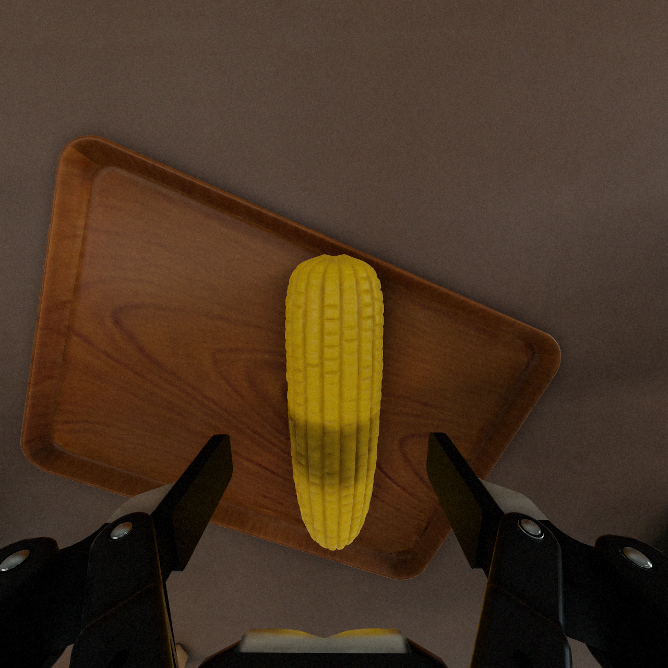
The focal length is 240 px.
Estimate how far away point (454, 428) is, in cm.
17.3
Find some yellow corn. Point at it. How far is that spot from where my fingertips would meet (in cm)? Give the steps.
Where the fingertips would meet: pixel (329, 435), depth ~ 11.9 cm
Yellow corn: pixel (322, 403), depth ~ 11.4 cm
Ahead = object depth - fingertip depth = 11.4 - 11.9 = -0.5 cm
Right of the fingertips ~ -0.3 cm
Down from the fingertips ~ -1.6 cm
Total distance = sqrt(ahead**2 + right**2 + down**2) = sqrt((-0.5)**2 + (-0.3)**2 + (-1.6)**2) = 1.7 cm
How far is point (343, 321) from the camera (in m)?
0.105
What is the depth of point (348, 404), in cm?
11.4
